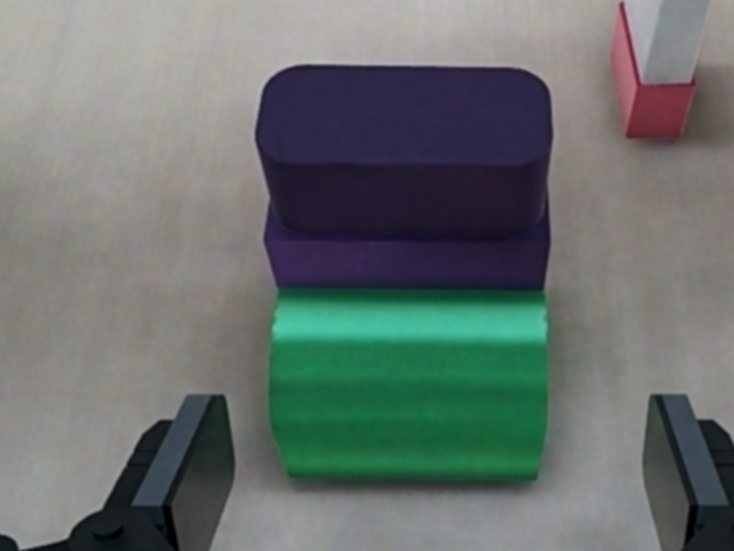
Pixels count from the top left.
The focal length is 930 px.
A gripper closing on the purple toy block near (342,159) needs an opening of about 0.057 metres.
